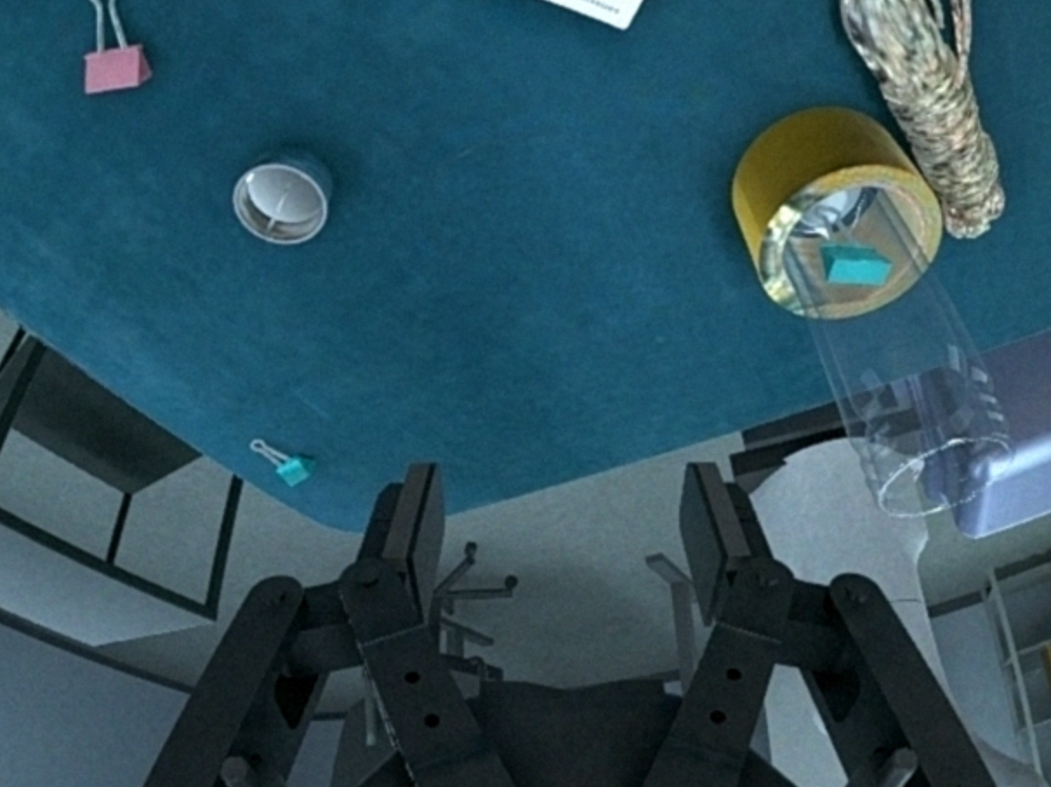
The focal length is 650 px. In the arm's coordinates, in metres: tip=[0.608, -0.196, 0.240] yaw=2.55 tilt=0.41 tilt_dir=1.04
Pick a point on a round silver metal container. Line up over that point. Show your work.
Round silver metal container: pixel (285, 197)
Going straight down, the gripper lands at: (543, 104)
Offset right in the image ≈ -0.136 m
Offset up in the image ≈ -0.040 m
Image right, in the arm's axes = (cos(yaw), sin(yaw)) = (cos(2.55), sin(2.55)) = (-0.830, 0.558)
Image up, in the arm's axes = (-sin(yaw), cos(yaw)) = (-0.558, -0.830)
Move = offset right × image right + offset up × image up = -0.136 × (-0.830, 0.558) + (-0.040) × (-0.558, -0.830) = (0.135, -0.043) m
Target = tip + move = (0.608, -0.196) + (0.135, -0.043) = (0.743, -0.239) m
Distance to move = √(0.135² + (-0.043)²) = 0.142 m
Already lined up (within 0.02 m)? 0.142 ≥ 0.02, so no
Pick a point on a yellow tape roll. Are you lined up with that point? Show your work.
Yellow tape roll: pixel (826, 143)
Going straight down, the gripper lands at: (543, 104)
Offset right in the image ≈ 0.131 m
Offset up in the image ≈ 0.005 m (measured in the arm's xy plane; from this camera angle, the point appears below the landing spot)
Image right, in the arm's axes = (cos(yaw), sin(yaw)) = (cos(2.55), sin(2.55)) = (-0.830, 0.558)
Image up, in the arm's axes = (-sin(yaw), cos(yaw)) = (-0.558, -0.830)
Move = offset right × image right + offset up × image up = 0.131 × (-0.830, 0.558) + 0.005 × (-0.558, -0.830) = (-0.112, 0.069) m
Target = tip + move = (0.608, -0.196) + (-0.112, 0.069) = (0.496, -0.127) m
Distance to move = √((-0.112)² + 0.069²) = 0.132 m
Lined up (within 0.02 m)? 0.132 ≥ 0.02, so no
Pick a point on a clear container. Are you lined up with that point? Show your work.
Clear container: pixel (872, 322)
Going straight down, the gripper lands at: (543, 104)
Offset right in the image ≈ 0.127 m
Offset up in the image ≈ -0.022 m
Image right, in the arm's axes = (cos(yaw), sin(yaw)) = (cos(2.55), sin(2.55)) = (-0.830, 0.558)
Image up, in the arm's axes = (-sin(yaw), cos(yaw)) = (-0.558, -0.830)
Move = offset right × image right + offset up × image up = 0.127 × (-0.830, 0.558) + (-0.022) × (-0.558, -0.830) = (-0.093, 0.089) m
Target = tip + move = (0.608, -0.196) + (-0.093, 0.089) = (0.515, -0.107) m
Distance to move = √((-0.093)² + 0.089²) = 0.129 m
Lined up (within 0.02 m)? 0.129 ≥ 0.02, so no
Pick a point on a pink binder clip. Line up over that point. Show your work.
Pink binder clip: pixel (120, 65)
Going straight down, the gripper lands at: (543, 104)
Offset right in the image ≈ -0.201 m
Offset up in the image ≈ 0.055 m
Image right, in the arm's axes = (cos(yaw), sin(yaw)) = (cos(2.55), sin(2.55)) = (-0.830, 0.558)
Image up, in the arm's axes = (-sin(yaw), cos(yaw)) = (-0.558, -0.830)
Move = offset right × image right + offset up × image up = -0.201 × (-0.830, 0.558) + 0.055 × (-0.558, -0.830) = (0.136, -0.158) m
Target = tip + move = (0.608, -0.196) + (0.136, -0.158) = (0.744, -0.354) m
Distance to move = √(0.136² + (-0.158)²) = 0.208 m
Already lined up (within 0.02 m)? 0.208 ≥ 0.02, so no
